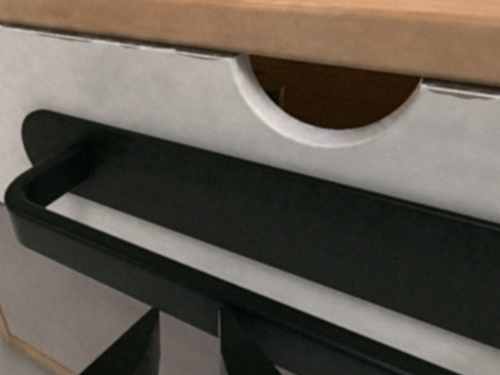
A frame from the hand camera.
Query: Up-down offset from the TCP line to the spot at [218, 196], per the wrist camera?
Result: Up: 0.6 inches.
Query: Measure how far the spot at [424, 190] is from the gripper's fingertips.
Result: About 2.2 inches.
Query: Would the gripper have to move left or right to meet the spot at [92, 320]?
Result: Left.
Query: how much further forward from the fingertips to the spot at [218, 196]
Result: About 1.5 inches.
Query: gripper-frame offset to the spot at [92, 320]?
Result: Left: 1.9 inches, down: 2.5 inches, forward: 3.7 inches.
